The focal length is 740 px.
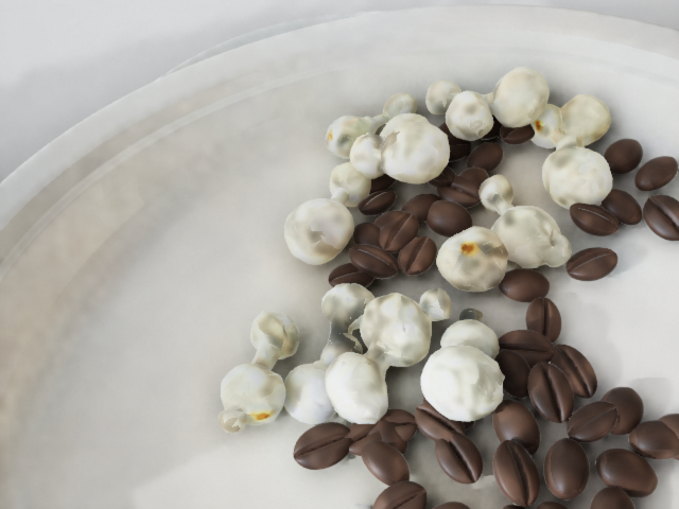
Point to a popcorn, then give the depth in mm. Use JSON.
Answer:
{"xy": [521, 224], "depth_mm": 155}

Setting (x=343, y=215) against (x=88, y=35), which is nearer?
(x=343, y=215)

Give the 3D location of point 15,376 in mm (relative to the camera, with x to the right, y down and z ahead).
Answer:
(-67, 25, 154)

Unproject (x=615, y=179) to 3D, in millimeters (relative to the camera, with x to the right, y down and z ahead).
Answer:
(66, -18, 177)

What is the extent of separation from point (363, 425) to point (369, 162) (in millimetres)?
62

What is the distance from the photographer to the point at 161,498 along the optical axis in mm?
139

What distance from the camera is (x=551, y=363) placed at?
14.5 centimetres

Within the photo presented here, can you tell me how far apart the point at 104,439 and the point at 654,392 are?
10.8cm

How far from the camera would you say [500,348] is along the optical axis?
0.148 meters

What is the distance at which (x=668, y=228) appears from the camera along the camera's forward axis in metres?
0.161

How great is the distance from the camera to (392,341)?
0.467ft

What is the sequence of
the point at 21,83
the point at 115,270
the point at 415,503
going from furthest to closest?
the point at 21,83 > the point at 115,270 > the point at 415,503

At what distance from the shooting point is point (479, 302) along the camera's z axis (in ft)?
0.521

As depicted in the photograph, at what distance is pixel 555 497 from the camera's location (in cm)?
13.2

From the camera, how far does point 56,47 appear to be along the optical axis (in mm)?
233

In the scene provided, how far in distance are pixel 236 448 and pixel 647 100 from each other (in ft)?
0.409

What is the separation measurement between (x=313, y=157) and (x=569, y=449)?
0.314ft

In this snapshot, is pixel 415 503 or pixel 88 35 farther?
pixel 88 35
